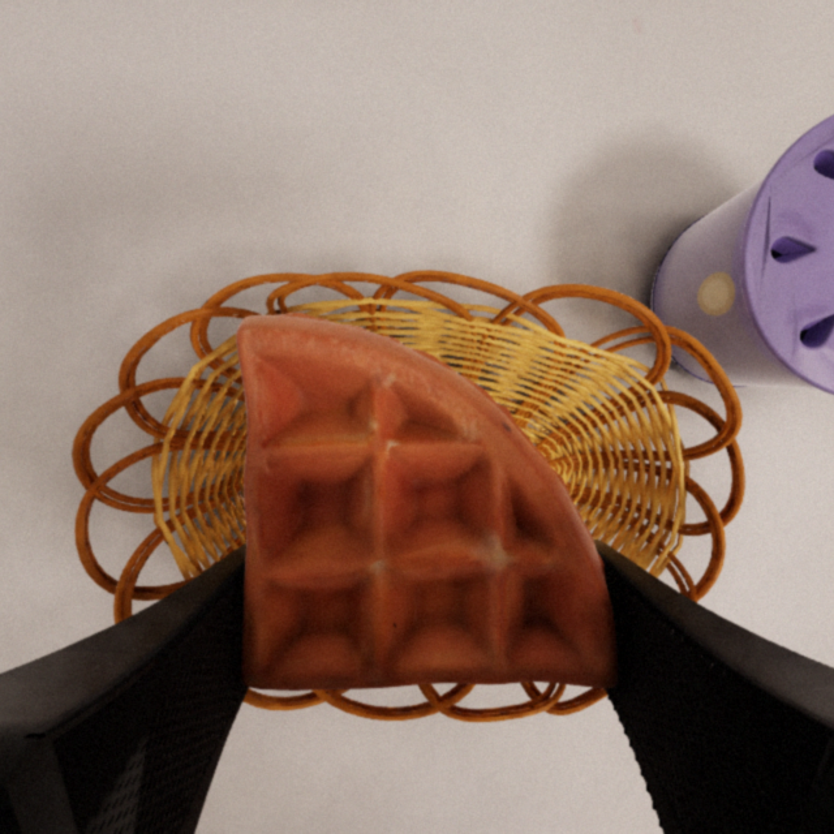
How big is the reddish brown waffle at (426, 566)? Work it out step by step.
Real size ≈ 6.9 cm
Opposite edges: (425, 351), (428, 683)
Apparent size = √((428 - 425)² + (683 - 351)²) = 332 px
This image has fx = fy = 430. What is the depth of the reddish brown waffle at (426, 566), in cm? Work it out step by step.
Depth = focal length × real size / apparent size = 430 × 6.9 / 332 = 8.9 cm
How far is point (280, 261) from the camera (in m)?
0.16
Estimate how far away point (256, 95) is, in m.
0.15
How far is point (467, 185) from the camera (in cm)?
15.6
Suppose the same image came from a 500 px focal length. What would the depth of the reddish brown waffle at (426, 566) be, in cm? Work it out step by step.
Depth = focal length × real size / apparent size = 500 × 6.9 / 332 = 10.4 cm
